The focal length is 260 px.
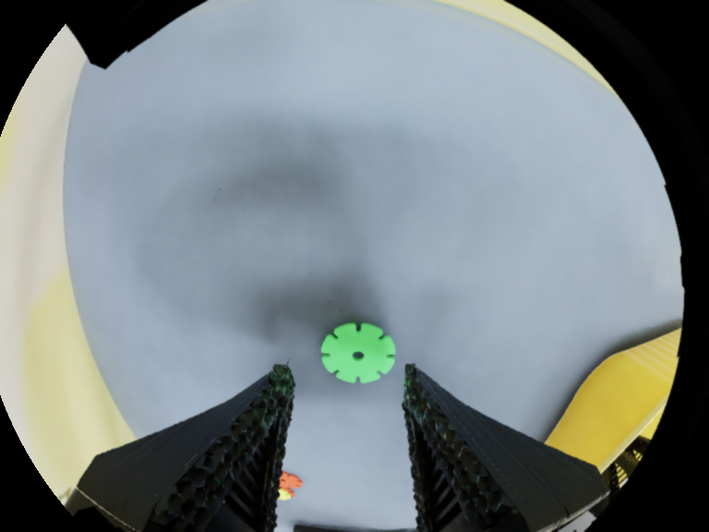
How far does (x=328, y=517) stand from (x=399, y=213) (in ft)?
1.042

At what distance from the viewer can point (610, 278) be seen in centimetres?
9.7

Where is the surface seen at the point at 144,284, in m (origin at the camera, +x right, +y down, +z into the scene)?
(-0.114, 0.010, 0.109)

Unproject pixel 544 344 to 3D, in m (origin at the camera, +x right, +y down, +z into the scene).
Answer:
(0.102, 0.042, 0.110)

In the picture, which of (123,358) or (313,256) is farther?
(123,358)

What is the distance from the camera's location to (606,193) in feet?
0.275

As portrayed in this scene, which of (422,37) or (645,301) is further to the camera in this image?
(645,301)

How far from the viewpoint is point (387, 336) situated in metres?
0.108

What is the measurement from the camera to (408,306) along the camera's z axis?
0.105m

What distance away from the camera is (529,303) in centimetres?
10.3

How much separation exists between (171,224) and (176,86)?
0.066m

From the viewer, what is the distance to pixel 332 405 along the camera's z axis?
0.411 ft

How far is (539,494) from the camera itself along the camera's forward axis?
0.021 meters

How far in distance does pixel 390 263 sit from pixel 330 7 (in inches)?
4.38

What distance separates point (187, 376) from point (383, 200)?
0.491 feet

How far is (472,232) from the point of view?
95 millimetres
